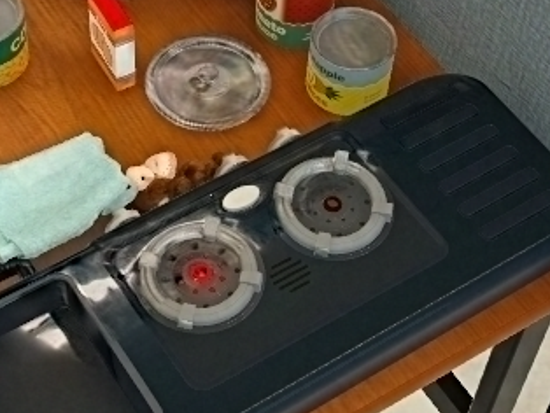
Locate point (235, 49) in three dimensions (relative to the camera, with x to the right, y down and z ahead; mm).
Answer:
(-32, -129, 1144)

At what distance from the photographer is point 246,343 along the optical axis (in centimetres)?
94.5

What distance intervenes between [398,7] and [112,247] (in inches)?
14.05

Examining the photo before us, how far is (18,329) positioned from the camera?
97.3 cm

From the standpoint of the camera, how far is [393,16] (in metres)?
1.176

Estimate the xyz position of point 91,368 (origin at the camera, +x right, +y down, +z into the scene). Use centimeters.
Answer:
(-12.6, 11.2, 96.1)

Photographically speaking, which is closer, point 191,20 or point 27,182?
point 27,182

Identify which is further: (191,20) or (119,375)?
(191,20)

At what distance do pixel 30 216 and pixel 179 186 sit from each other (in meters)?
0.112

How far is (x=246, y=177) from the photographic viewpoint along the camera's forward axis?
102.1 centimetres

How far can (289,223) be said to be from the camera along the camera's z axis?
994 millimetres

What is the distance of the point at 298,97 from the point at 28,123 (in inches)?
8.50

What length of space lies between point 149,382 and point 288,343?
97 mm

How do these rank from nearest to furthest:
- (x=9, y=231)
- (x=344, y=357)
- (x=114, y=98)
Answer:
(x=344, y=357) < (x=9, y=231) < (x=114, y=98)

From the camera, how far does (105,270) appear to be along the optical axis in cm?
96.8

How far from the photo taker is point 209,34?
1.149m

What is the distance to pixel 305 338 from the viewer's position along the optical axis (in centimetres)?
94.7
